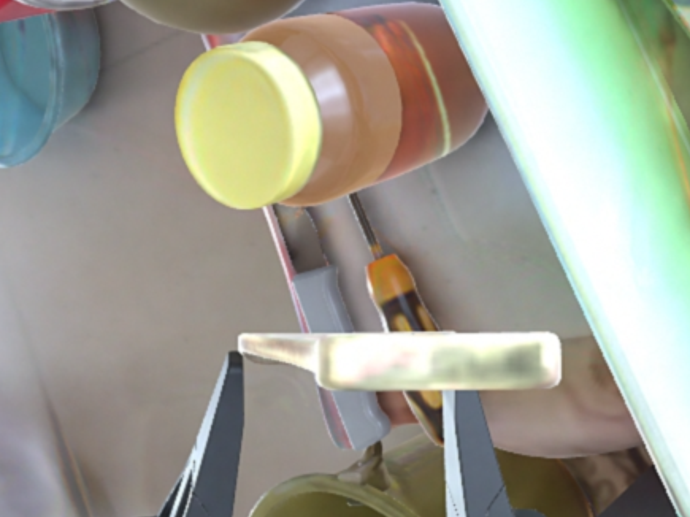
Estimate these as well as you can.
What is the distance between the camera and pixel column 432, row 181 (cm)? approx. 60.9 centimeters
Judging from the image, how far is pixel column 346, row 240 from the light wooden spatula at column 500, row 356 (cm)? approx. 54.7 centimeters
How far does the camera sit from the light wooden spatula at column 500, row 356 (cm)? approx. 11.1 centimeters
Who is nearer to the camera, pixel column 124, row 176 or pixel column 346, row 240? pixel column 346, row 240
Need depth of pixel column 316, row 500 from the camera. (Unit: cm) approx. 113.8 centimeters
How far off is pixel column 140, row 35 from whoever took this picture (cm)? approx. 139.4 centimeters
